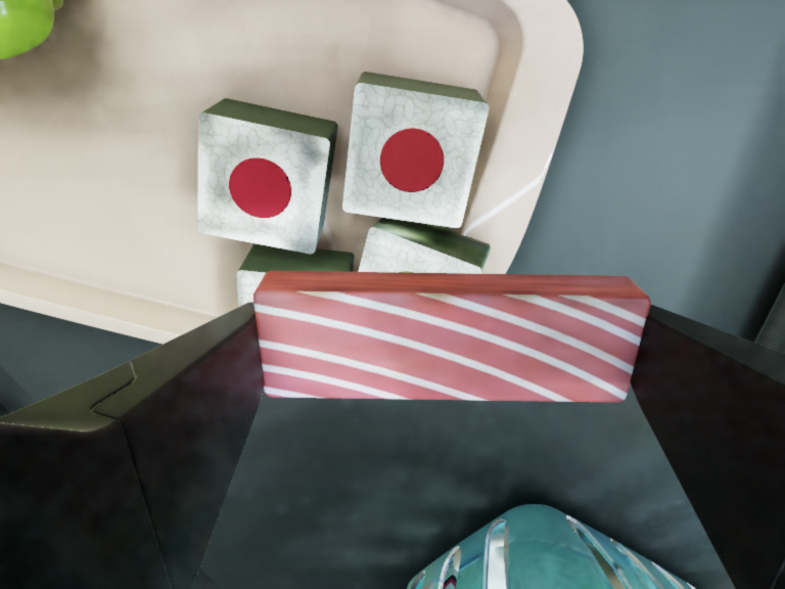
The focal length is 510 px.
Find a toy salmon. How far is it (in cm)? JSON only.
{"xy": [363, 338], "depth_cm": 10.0}
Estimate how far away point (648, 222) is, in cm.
18.1
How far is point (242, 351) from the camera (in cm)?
9.2
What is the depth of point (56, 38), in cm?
15.2
